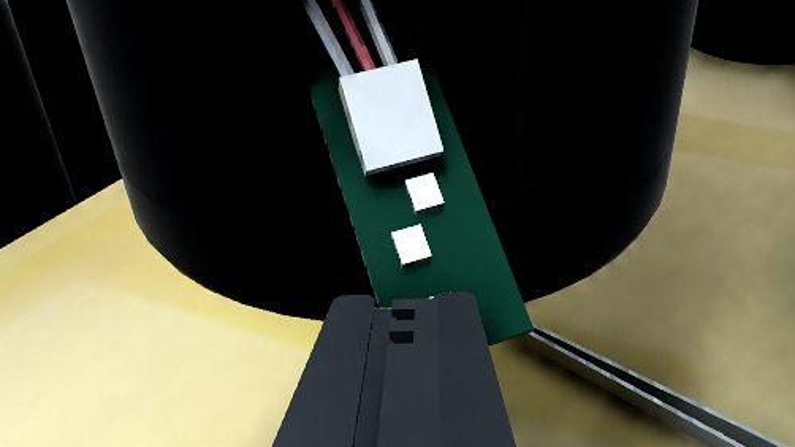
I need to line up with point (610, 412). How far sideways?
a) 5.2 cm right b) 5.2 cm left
a
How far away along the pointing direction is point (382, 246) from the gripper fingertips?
0.9 cm.
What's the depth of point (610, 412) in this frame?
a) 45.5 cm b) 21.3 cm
b
